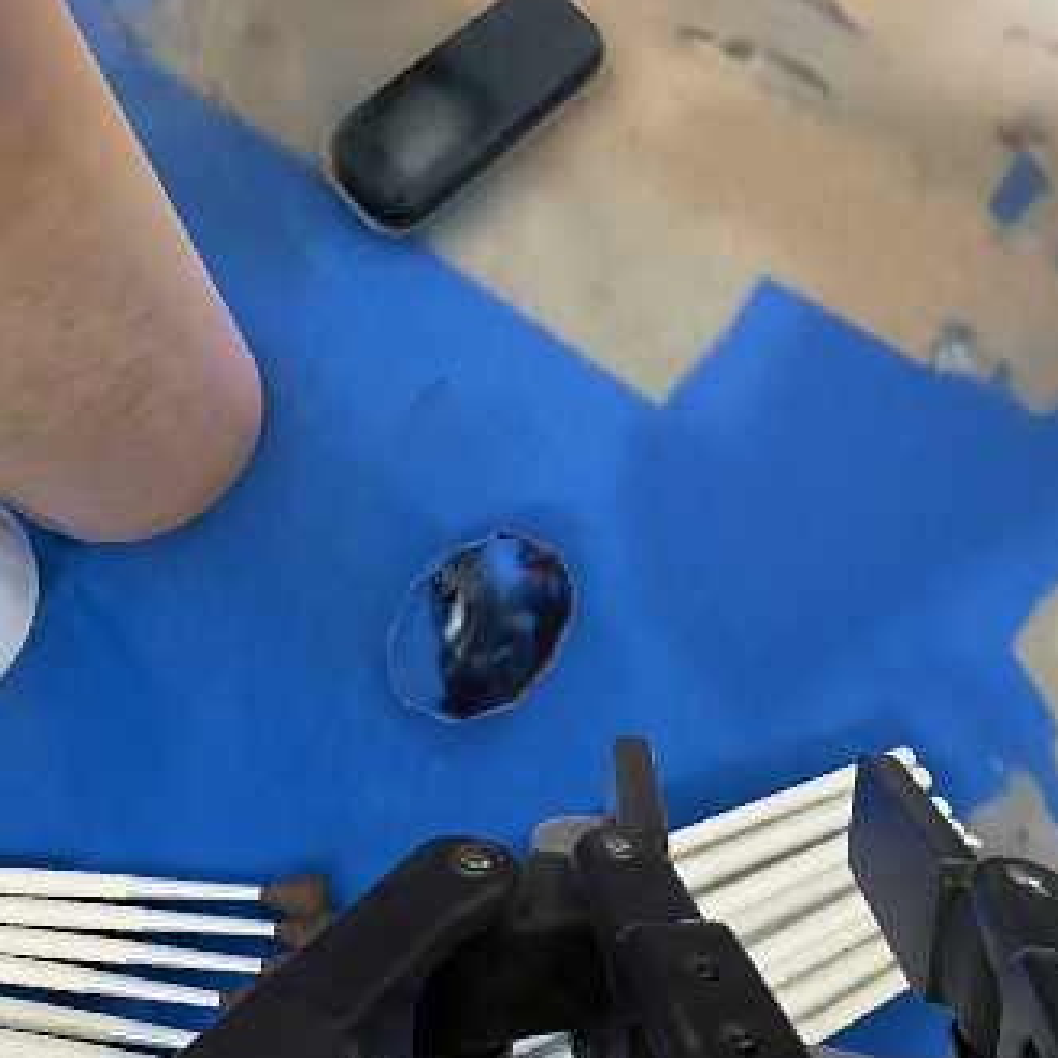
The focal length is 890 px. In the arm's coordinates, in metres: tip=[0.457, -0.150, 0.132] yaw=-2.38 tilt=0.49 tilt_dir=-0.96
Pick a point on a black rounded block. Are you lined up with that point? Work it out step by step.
Black rounded block: pixel (472, 91)
Going straight down, the gripper lands at: (633, 801)
Error right in the picture ≈ -0.074 m
Error up in the picture ≈ 0.253 m
Picture right, in the arm's axes = (cos(yaw), sin(yaw)) = (cos(-2.38), sin(-2.38)) = (-0.724, -0.690)
Picture up, in the arm's axes = (-sin(yaw), cos(yaw)) = (0.690, -0.724)
Move = error right × picture right + error up × picture up = -0.074 × (-0.724, -0.690) + 0.253 × (0.690, -0.724) = (0.228, -0.132) m
New position = tip + move = (0.457, -0.150) + (0.228, -0.132) = (0.685, -0.282) m
Length of the move = √(0.228² + (-0.132)²) = 0.263 m
Lined up (within 0.02 m)? 0.263 ≥ 0.02, so no
